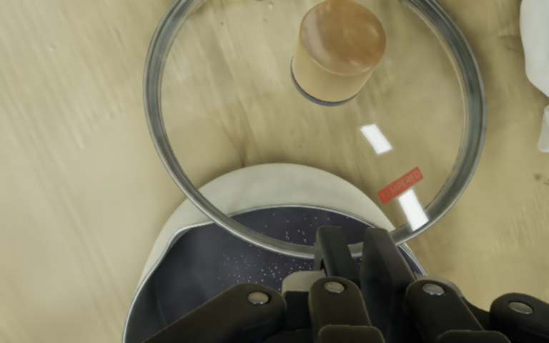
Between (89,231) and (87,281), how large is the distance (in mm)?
34

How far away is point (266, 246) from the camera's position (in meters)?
0.230

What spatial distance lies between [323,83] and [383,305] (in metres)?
0.108

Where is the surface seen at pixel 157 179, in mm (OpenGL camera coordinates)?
(-70, -5, -322)

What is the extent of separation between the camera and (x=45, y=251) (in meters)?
0.331

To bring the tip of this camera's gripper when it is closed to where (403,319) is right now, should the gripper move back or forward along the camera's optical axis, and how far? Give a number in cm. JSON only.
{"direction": "back", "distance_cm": 4.4}

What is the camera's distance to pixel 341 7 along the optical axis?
220 mm

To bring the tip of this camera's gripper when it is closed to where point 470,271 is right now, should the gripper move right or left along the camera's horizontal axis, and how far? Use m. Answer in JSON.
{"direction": "right", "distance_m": 0.105}

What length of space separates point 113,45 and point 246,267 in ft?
0.506

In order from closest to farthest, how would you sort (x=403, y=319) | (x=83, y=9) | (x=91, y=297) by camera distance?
1. (x=403, y=319)
2. (x=83, y=9)
3. (x=91, y=297)

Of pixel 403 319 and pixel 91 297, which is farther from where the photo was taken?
pixel 91 297

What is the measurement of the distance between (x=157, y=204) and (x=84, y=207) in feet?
0.144

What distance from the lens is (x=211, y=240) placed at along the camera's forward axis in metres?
0.331

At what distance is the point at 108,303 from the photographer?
34.3cm

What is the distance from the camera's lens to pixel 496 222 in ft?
1.126

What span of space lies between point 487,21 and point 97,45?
222 millimetres

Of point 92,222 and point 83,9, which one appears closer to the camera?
point 83,9

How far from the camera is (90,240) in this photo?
331 mm

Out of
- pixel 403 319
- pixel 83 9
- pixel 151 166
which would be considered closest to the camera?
pixel 403 319

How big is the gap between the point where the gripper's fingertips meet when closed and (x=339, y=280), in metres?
0.045

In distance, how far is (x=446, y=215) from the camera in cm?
34.0

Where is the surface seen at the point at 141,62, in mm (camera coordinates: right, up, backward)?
(-75, 62, -303)

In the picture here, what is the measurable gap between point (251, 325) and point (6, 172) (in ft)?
0.855

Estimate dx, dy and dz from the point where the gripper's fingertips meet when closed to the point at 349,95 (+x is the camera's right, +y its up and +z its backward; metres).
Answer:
(0.009, 0.060, -0.063)

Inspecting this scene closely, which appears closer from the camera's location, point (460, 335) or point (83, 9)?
point (460, 335)

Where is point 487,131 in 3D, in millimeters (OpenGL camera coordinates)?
(129, 25, -326)

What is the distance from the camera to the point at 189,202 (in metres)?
0.300
